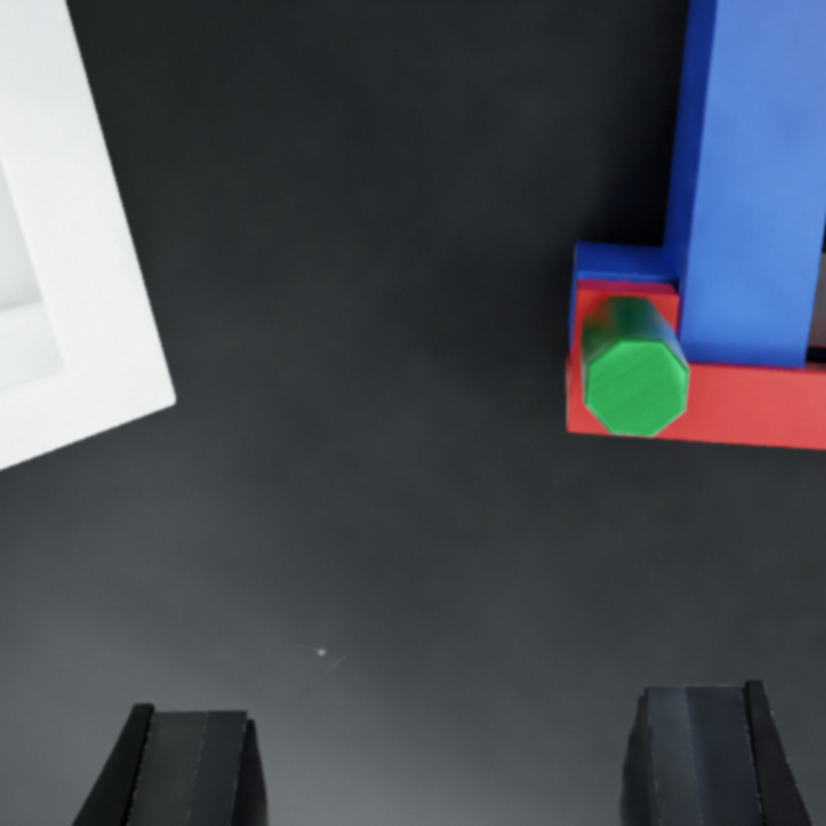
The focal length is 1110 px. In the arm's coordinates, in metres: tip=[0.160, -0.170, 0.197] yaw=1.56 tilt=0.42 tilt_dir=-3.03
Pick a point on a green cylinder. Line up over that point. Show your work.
Green cylinder: at (649, 394)
Going straight down, the gripper lands at: (501, 416)
Gap right in the picture ≈ 0.024 m
Gap up in the picture ≈ 0.027 m
Picture right, in the arm's axes = (cos(yaw), sin(yaw)) = (cos(1.56), sin(1.56)) = (0.011, 1.000)
Picture up, in the arm's axes = (-sin(yaw), cos(yaw)) = (-1.000, 0.011)
Move = gap right · picture right + gap up · picture up = 0.024 · (0.011, 1.000) + 0.027 · (-1.000, 0.011) = (-0.027, 0.024) m
Goal = tip + move = (0.160, -0.170) + (-0.027, 0.024) = (0.133, -0.146) m
Length of the move = √((-0.027)² + 0.024²) = 0.036 m
Lined up already (within 0.02 m)? 0.036 ≥ 0.02, so no
